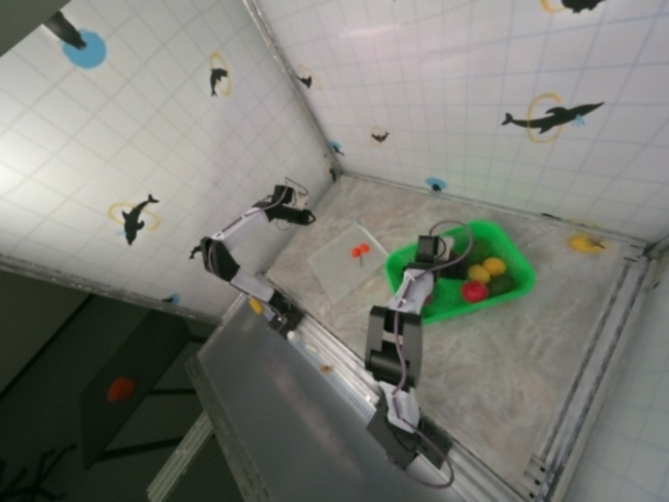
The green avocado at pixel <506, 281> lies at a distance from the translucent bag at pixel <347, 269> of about 21.5 inches.
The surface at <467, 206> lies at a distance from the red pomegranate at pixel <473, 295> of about 15.3 inches.
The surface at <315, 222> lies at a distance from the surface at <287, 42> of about 28.1 inches.
